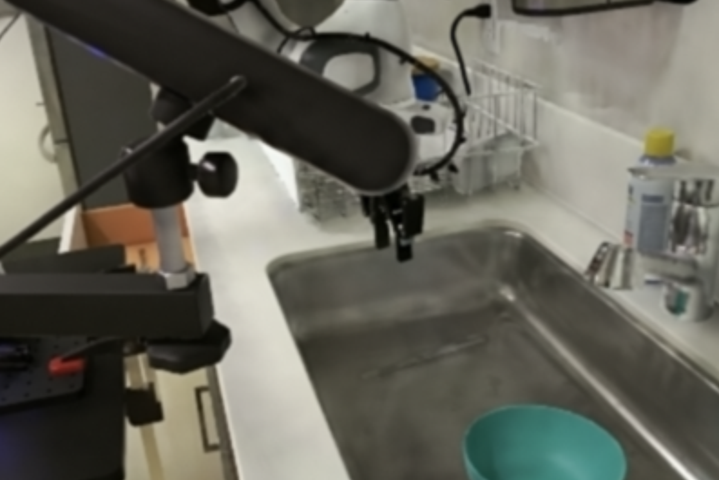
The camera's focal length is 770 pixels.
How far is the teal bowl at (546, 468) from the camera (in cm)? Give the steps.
True size ≈ 16.9 cm
Edges: (467, 470), (626, 470)
Apparent size = 626 − 467 = 159 px
Distance from the camera = focal length × true size ÷ apparent size = 770 × 16.9 ÷ 159 = 81.8 cm
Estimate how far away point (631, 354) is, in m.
0.968
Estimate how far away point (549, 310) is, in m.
1.163
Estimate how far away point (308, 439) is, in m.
0.782
